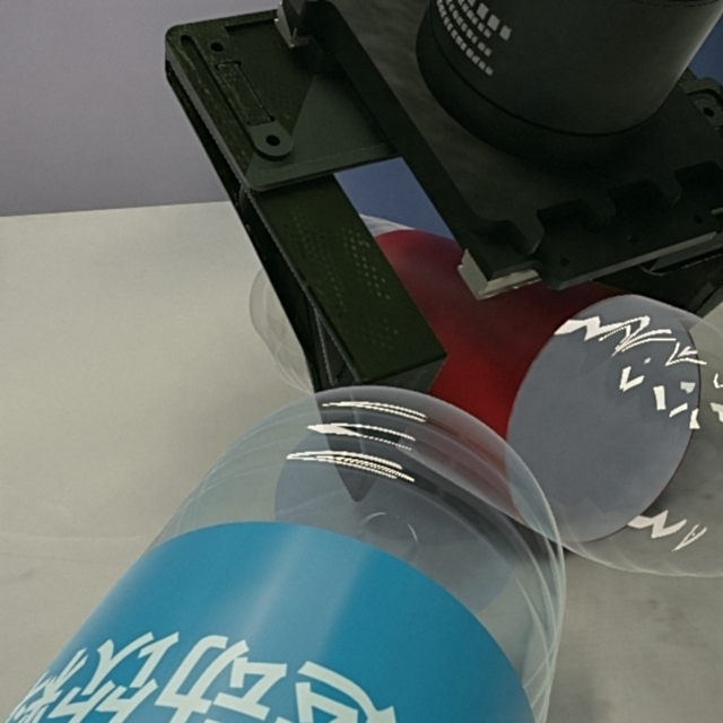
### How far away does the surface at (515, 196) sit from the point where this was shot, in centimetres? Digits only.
23.2

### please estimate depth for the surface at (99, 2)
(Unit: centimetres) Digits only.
71.7

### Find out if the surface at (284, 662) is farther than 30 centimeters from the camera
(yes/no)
no

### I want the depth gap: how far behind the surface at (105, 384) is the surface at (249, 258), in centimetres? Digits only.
13.9

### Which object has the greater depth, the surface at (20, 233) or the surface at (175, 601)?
surface at (20, 233)

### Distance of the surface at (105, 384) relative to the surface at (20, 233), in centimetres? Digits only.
28.6

